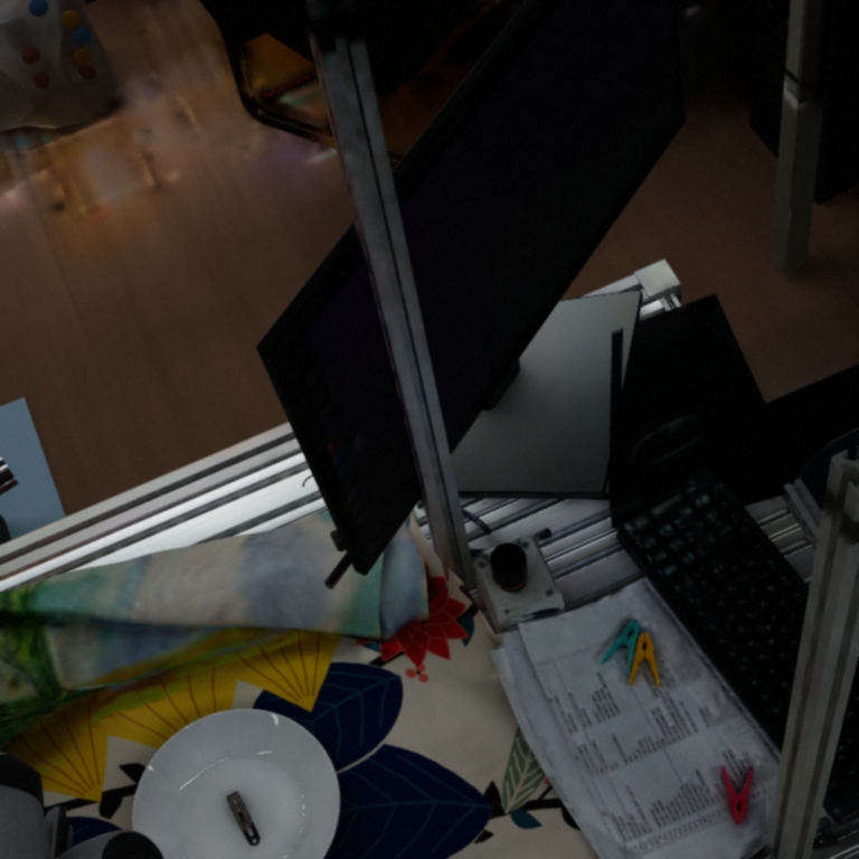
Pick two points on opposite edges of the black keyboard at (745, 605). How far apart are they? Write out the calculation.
Physical size ≈ 13.1 cm
Edge pixels: (696, 644), (794, 569)
Apparent size = sqrt((794 - 696)^2 + (644 - 569)^2) = 123 px
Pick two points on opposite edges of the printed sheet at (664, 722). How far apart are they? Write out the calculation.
Physical size ≈ 16.5 cm
Edge pixels: (581, 763), (731, 690)
Apparent size = sqrt((731 - 581)^2 + (763 - 690)^2) = 167 px
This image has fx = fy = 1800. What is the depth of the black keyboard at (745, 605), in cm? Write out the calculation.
Depth = focal length * physical size / apparent size = 1800 * 13.1 / 123 = 191.7 cm
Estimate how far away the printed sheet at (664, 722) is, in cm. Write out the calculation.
Depth = focal length * physical size / apparent size = 1800 * 16.5 / 167 = 177.8 cm
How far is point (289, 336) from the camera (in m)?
1.390
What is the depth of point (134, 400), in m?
2.906
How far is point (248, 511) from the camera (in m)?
1.925
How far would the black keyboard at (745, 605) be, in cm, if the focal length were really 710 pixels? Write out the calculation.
Depth = focal length * physical size / apparent size = 710 * 13.1 / 123 = 75.6 cm
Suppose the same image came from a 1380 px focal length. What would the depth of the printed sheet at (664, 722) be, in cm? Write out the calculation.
Depth = focal length * physical size / apparent size = 1380 * 16.5 / 167 = 136.3 cm
